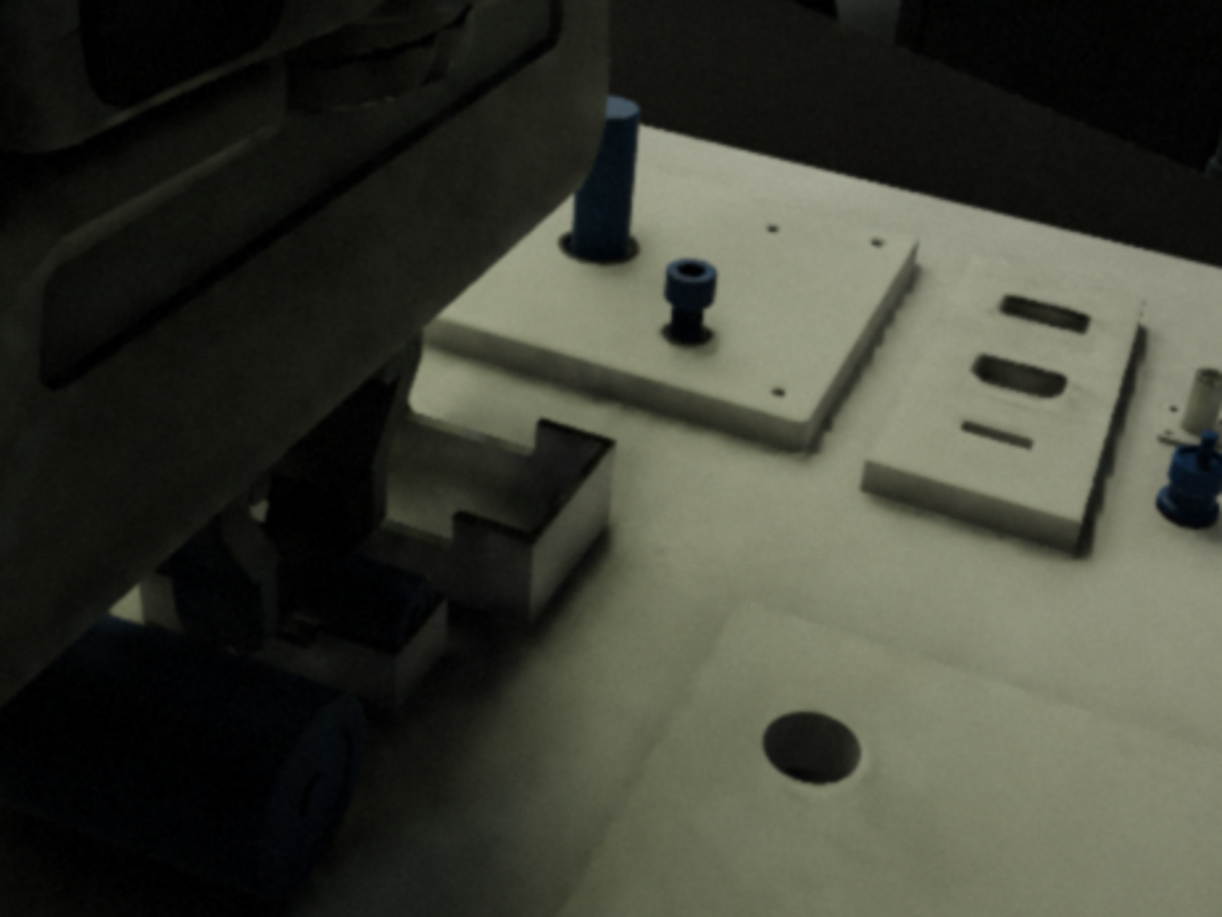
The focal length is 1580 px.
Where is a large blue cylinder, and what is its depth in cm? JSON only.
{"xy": [127, 712], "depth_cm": 23.6}
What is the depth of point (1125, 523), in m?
0.360
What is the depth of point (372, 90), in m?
0.217
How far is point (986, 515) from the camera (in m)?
0.350
